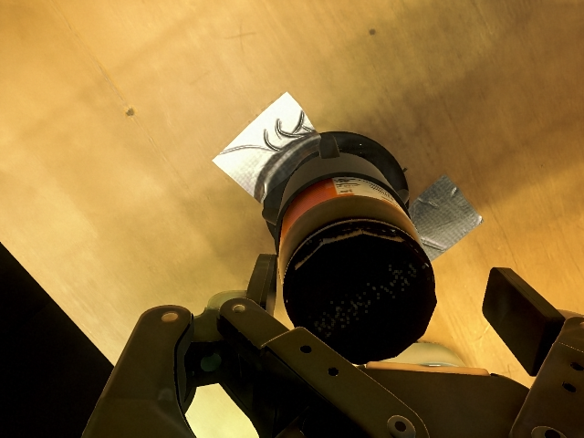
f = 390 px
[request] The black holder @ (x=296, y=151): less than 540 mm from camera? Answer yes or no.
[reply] yes
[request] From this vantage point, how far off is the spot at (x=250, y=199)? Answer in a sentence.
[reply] From the viewpoint of this photo, the spot at (x=250, y=199) is 285 mm away.
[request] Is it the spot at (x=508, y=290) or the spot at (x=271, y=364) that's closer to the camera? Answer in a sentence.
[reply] Out of the spot at (x=508, y=290) and the spot at (x=271, y=364), closest to the camera is the spot at (x=271, y=364).
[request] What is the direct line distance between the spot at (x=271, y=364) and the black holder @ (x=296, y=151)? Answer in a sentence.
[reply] The spot at (x=271, y=364) and the black holder @ (x=296, y=151) sit about 194 mm from each other.
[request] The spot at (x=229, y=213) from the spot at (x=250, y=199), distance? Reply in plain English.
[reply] Straight-line distance, the spot at (x=229, y=213) to the spot at (x=250, y=199): 19 mm.
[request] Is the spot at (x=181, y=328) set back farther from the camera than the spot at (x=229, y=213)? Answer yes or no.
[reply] no
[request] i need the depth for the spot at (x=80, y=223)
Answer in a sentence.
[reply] The distance from the camera to the spot at (x=80, y=223) is 294 mm.
